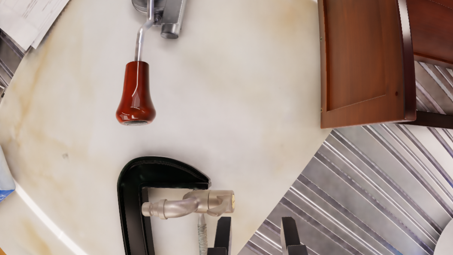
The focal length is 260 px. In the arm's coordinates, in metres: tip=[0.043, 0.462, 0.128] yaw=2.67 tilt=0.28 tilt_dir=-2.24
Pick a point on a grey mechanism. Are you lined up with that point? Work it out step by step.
Grey mechanism: pixel (168, 9)
Where the gripper would land: (248, 183)
Offset right in the image ≈ -0.111 m
Offset up in the image ≈ 0.242 m
Image right, in the arm's axes = (cos(yaw), sin(yaw)) = (cos(2.67), sin(2.67)) = (-0.891, 0.454)
Image up, in the arm's axes = (-sin(yaw), cos(yaw)) = (-0.454, -0.891)
Move = offset right × image right + offset up × image up = -0.111 × (-0.891, 0.454) + 0.242 × (-0.454, -0.891) = (-0.011, -0.266) m
New position = tip + move = (0.043, 0.462) + (-0.011, -0.266) = (0.032, 0.196) m
Distance to move = √((-0.011)² + (-0.266)²) = 0.266 m
Lined up (within 0.02 m)? 0.266 ≥ 0.02, so no
